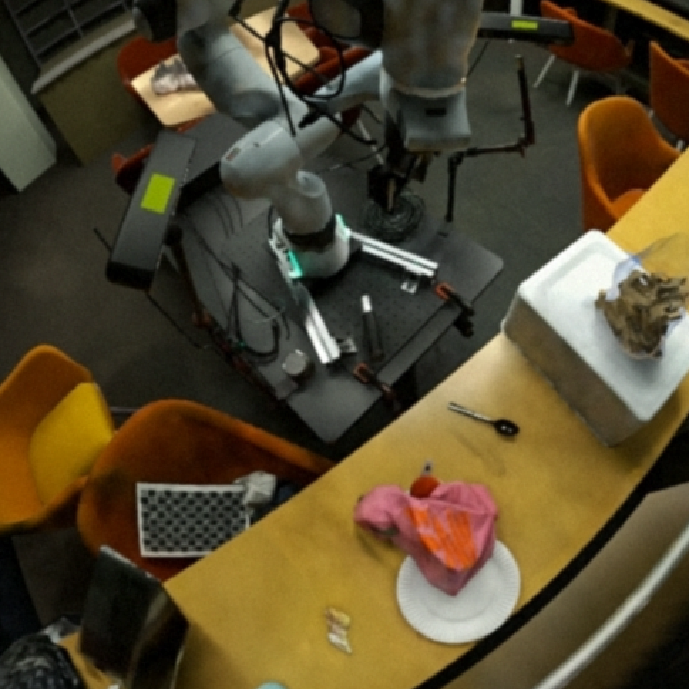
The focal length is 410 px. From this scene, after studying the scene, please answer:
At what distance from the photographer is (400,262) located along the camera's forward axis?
923 mm

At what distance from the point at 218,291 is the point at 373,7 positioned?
2.890 feet

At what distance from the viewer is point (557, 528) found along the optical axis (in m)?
0.664

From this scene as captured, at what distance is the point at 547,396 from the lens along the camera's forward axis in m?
0.781

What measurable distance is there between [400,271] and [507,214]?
1275 mm

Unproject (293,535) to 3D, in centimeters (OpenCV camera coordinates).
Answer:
(-10.6, 38.2, 75.9)

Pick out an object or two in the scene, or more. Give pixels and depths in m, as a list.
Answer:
- calibration board [172, 510]: 0.953 m
- laptop [130, 648]: 0.672 m
- chair [12, 433]: 1.247 m
- white storage box [544, 328]: 0.705 m

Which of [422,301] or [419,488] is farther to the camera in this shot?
[422,301]

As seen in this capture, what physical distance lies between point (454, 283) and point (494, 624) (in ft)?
2.432

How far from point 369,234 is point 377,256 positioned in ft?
0.361

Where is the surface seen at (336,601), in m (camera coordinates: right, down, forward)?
(-0.026, 0.495, 0.688)

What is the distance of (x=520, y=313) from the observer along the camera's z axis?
0.756m

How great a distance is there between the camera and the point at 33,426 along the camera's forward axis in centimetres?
132.6

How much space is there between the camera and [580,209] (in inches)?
72.08

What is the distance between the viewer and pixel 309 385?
2.924ft

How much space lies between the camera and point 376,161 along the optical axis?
2.230 metres

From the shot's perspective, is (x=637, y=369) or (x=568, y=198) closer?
(x=637, y=369)

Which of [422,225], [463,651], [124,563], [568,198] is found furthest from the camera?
[568,198]
